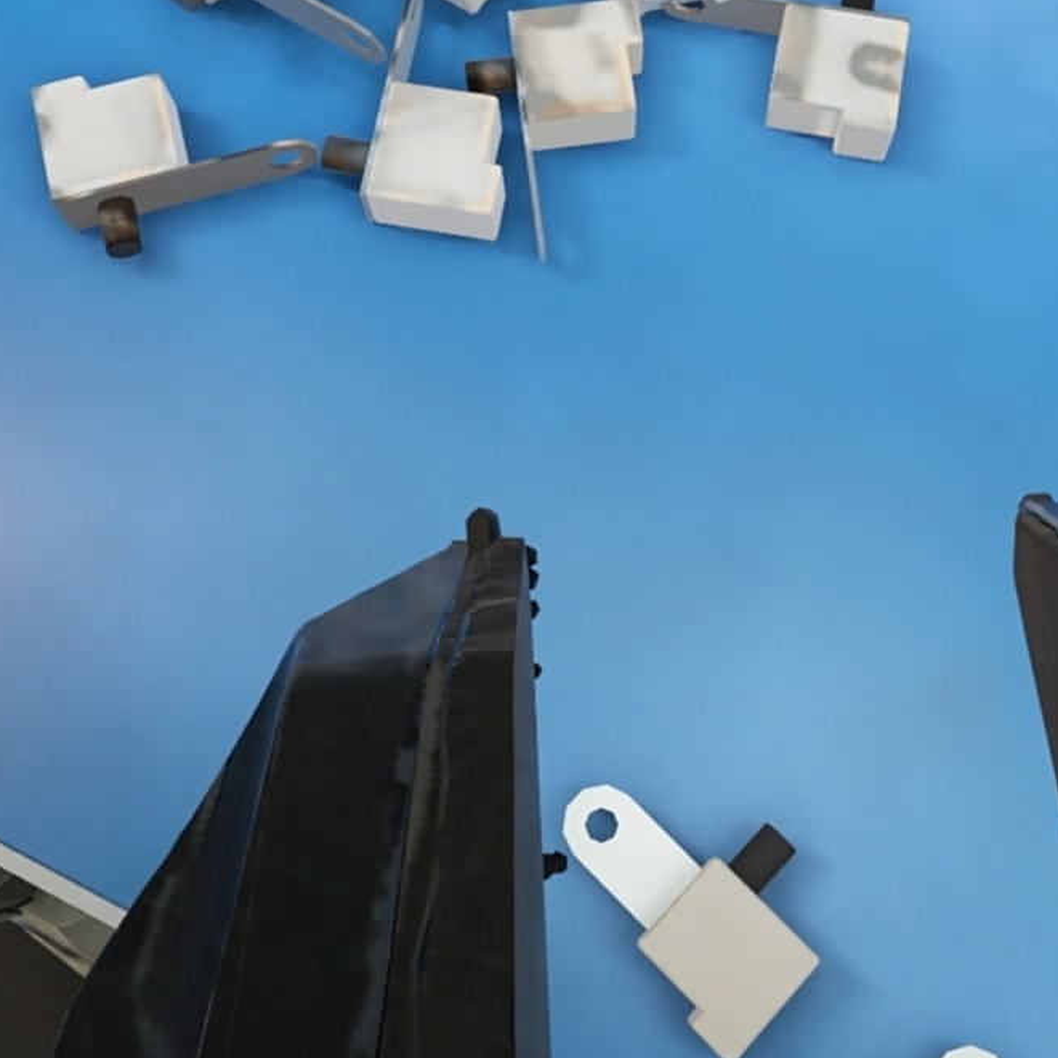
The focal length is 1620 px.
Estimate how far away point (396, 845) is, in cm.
6.5
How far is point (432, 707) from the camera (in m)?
0.073
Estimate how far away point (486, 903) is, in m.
0.062
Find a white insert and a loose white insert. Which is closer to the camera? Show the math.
White insert: at (734, 944), depth ≈ 19.2 cm
Loose white insert: at (432, 141), depth ≈ 22.8 cm
Comparison: 19.2 < 22.8
Closer to the camera: white insert
